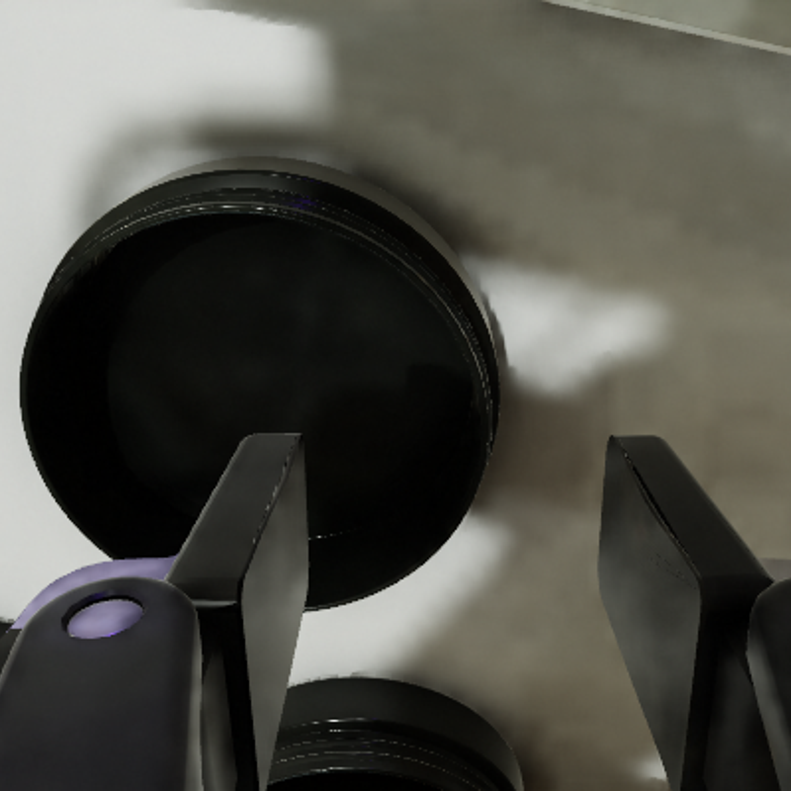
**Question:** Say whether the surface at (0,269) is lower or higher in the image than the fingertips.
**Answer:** higher

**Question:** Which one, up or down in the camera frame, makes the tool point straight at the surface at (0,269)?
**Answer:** up

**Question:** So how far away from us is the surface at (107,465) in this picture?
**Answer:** about 18.1cm

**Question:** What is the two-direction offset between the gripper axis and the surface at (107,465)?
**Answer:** 7.5cm left, 2.6cm down

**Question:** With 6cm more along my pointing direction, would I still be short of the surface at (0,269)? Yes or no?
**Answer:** yes

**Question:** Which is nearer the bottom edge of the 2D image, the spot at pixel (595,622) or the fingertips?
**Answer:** the spot at pixel (595,622)

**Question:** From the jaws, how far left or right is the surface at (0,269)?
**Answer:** 9.3cm left

